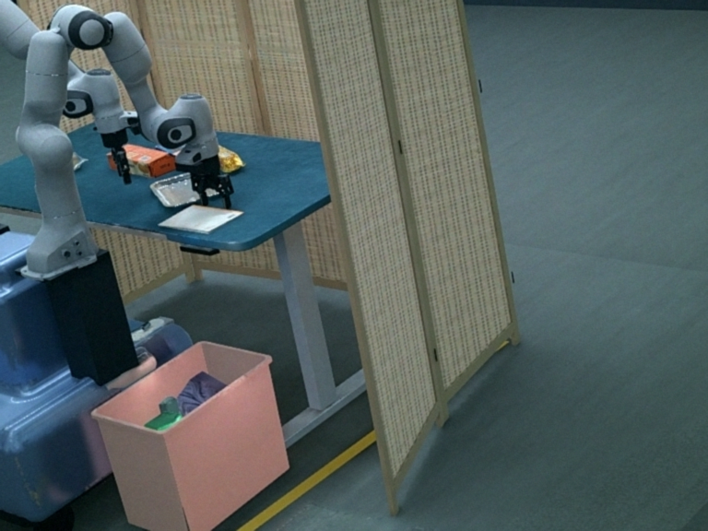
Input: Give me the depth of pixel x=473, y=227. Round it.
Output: 482 centimetres
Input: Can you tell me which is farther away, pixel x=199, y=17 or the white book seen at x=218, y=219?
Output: pixel x=199, y=17
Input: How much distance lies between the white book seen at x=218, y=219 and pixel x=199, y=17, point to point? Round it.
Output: 132 centimetres
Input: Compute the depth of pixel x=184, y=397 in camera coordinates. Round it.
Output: 454 centimetres
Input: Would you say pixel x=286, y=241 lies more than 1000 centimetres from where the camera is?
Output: no
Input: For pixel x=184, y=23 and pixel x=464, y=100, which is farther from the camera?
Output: pixel x=184, y=23
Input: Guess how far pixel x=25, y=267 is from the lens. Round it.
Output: 436 centimetres
